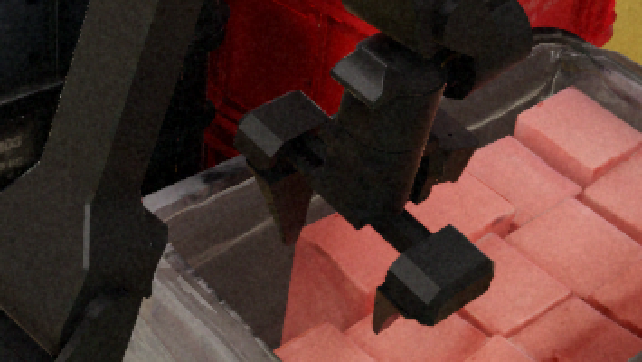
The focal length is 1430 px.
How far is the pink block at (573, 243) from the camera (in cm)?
125.3
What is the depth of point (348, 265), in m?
1.149
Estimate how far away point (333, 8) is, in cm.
143.4
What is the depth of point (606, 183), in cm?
126.4
